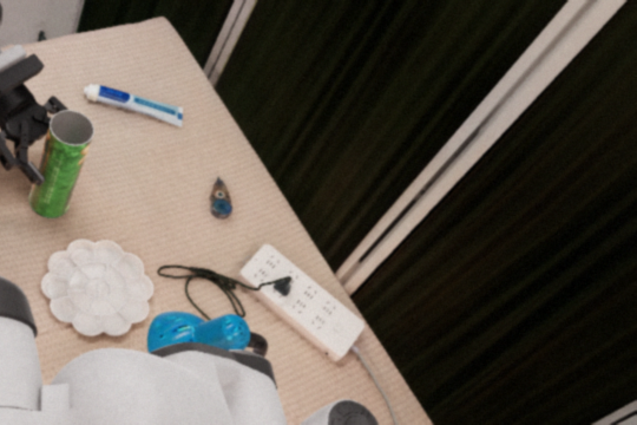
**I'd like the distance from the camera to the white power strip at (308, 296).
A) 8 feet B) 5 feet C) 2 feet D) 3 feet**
B

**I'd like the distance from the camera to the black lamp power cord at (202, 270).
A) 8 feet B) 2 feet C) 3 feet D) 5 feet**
D

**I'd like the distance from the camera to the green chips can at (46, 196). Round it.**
5 feet

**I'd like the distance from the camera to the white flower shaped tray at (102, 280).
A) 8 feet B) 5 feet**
B

